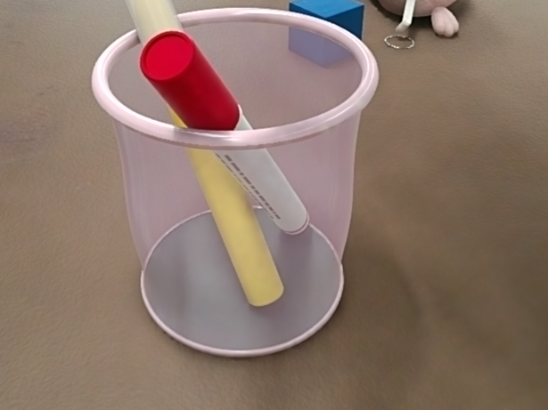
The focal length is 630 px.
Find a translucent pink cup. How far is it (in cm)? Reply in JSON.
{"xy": [255, 193], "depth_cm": 17.9}
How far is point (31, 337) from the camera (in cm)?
22.9
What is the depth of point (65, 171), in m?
0.31
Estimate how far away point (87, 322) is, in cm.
23.4
